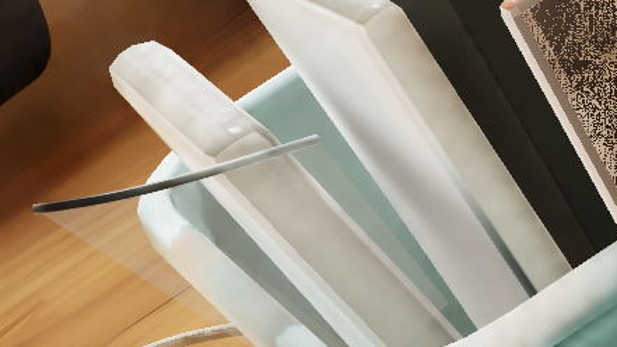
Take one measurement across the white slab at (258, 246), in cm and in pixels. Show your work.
Actual size ≈ 6.5 cm
Endpoints: (211, 323), (321, 145)
Apparent size = sqrt((321 - 211)^2 + (323 - 145)^2) = 209 px
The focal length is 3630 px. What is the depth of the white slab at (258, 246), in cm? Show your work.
Depth = focal length * actual size / apparent size = 3630 * 6.5 / 209 = 112.9 cm
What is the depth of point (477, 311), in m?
1.236
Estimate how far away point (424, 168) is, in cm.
113.8
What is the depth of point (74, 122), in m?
1.996
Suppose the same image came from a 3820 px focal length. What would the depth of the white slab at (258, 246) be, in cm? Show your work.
Depth = focal length * actual size / apparent size = 3820 * 6.5 / 209 = 118.8 cm
